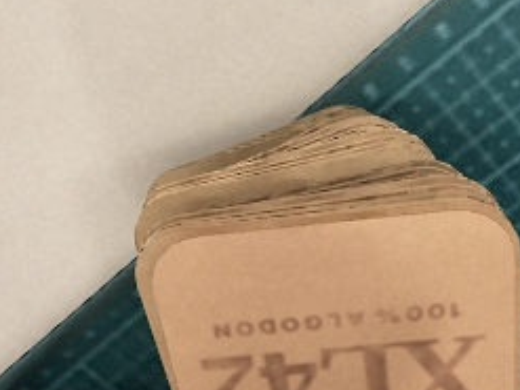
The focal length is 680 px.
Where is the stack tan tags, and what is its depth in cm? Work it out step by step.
Position in the image: (238, 313)
Edge pixels: (172, 368), (513, 332)
Apparent span = sqrt((513 - 172)**2 + (368 - 332)**2) = 343 px
Real span ~ 5.9 cm
Distance = focal length * real span / apparent span = 680 * 5.9 / 343 = 11.7 cm
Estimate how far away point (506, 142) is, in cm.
15.8
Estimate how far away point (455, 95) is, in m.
0.154
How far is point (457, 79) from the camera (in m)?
0.152
